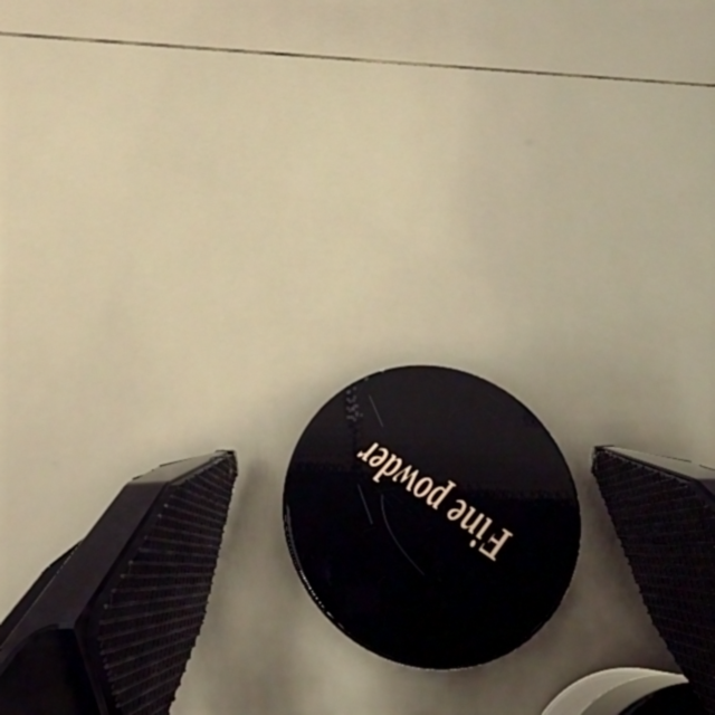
Compute the depth of the spot at (x=340, y=440) in camera coordinates. Use meters.
0.091 m
Length of the straight line joining the spot at (x=340, y=440) and the spot at (x=385, y=254) in meters?
0.071 m
In this picture, how far from the camera is the spot at (x=459, y=272) in meters?
0.142 m
what's the real distance the spot at (x=459, y=272) to the spot at (x=227, y=170)
Use meters.
0.082 m
Please determine whether the spot at (x=76, y=48) is closer to the camera than the spot at (x=385, y=254).
no
Which sits in front relative to the camera, the spot at (x=92, y=381) or the spot at (x=227, y=170)?
the spot at (x=92, y=381)
Find the distance between the spot at (x=617, y=39) and the camera. Use meters.
0.195 m
